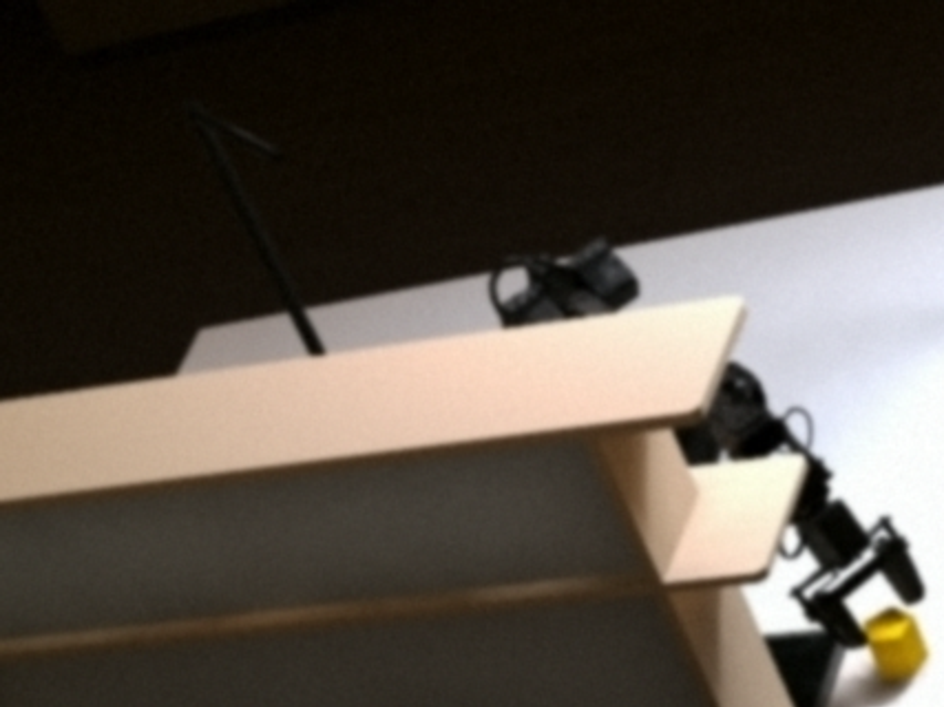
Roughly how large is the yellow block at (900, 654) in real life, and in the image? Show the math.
True size ≈ 5.3 cm
Edge pixels: (883, 612), (910, 678)
Size in the image = √((910 − 883)² + (678 − 612)²) = 71 px
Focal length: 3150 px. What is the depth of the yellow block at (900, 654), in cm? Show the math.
Distance = focal length × true size ÷ size in the image = 3150 × 5.3 ÷ 71 = 235.1 cm
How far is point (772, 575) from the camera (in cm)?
271.9
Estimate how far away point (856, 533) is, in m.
2.316
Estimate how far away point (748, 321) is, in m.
3.056
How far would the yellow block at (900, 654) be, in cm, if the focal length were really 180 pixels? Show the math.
Distance = focal length × true size ÷ size in the image = 180 × 5.3 ÷ 71 = 13.4 cm
